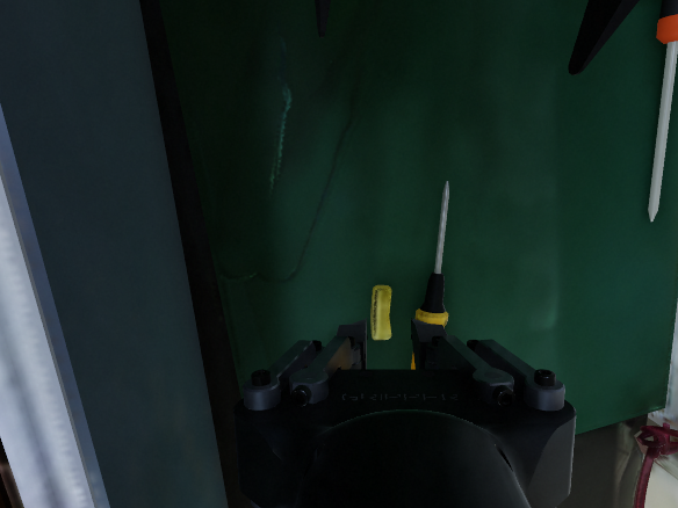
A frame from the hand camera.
- shallower of the yellow screwdriver at (428, 307) and point (488, 392): Point (488, 392).
- shallower of point (358, 352) and point (273, 432): Point (273, 432).
- shallower of point (293, 393) and point (115, 401): Point (115, 401).
